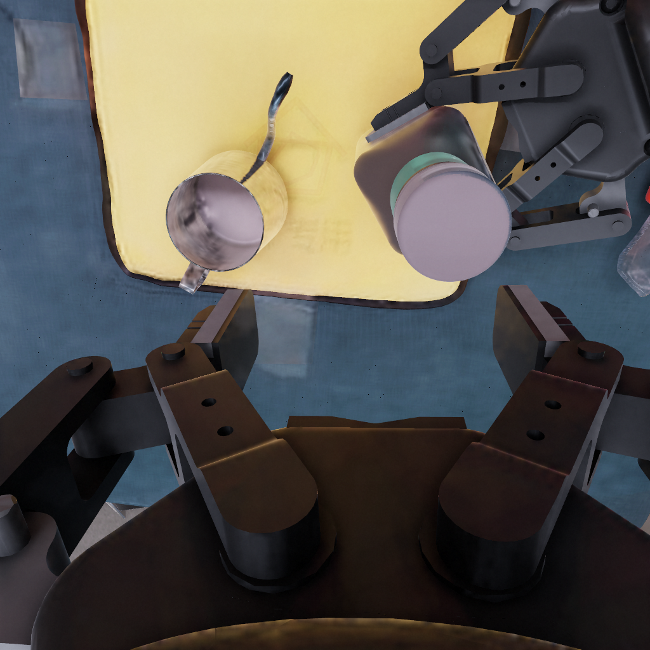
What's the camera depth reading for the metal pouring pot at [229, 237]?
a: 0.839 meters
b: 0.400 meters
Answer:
b: 0.400 meters
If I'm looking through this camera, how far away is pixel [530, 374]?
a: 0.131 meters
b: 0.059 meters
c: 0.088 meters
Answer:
c: 0.088 meters
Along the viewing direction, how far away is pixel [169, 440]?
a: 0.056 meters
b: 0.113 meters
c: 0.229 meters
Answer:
b: 0.113 meters
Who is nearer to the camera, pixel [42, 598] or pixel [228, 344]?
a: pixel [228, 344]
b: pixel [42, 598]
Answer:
b: pixel [42, 598]
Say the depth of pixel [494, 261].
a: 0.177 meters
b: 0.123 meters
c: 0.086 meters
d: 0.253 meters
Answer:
a: 0.177 meters
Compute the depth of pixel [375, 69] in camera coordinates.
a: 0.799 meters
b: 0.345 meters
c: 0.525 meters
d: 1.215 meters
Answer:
b: 0.345 meters
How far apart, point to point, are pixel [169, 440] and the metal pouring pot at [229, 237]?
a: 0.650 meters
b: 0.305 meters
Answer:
b: 0.305 meters
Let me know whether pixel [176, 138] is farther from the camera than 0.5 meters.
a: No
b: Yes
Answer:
a: No
